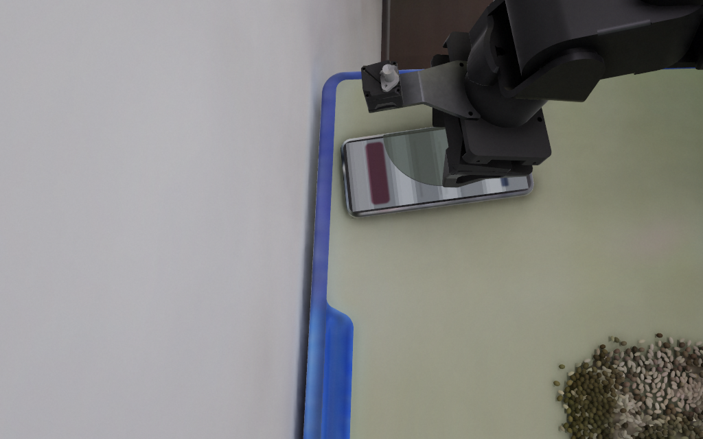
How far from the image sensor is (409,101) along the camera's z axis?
0.488 metres

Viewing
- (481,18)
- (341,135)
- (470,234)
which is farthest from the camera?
(341,135)

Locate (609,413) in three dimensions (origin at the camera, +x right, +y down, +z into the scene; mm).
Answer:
(199, 150, 545)

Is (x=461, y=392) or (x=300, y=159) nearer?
(x=461, y=392)

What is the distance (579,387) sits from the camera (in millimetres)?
556

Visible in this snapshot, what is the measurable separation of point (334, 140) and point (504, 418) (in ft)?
0.939

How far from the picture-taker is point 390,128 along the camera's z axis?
2.141 feet

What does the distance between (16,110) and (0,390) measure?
8.3cm

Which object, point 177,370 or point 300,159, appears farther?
point 300,159

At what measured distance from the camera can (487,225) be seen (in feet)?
2.007

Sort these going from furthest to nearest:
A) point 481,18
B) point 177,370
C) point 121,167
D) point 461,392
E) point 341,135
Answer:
point 341,135
point 461,392
point 481,18
point 177,370
point 121,167

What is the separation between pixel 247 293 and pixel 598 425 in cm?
29.4

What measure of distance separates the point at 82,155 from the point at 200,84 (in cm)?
13.4

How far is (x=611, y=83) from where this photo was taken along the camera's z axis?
0.640 m

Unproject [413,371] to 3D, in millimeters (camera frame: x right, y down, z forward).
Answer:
(51, 125, 580)

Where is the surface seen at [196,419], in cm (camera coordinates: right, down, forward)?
(-8.0, 10.3, 36.3)

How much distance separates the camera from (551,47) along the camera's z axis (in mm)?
410

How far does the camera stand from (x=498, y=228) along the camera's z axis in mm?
610

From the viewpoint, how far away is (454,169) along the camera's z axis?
20.07 inches

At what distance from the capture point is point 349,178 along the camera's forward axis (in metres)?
0.632

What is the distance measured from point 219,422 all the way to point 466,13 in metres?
1.369

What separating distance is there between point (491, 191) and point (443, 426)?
0.664ft
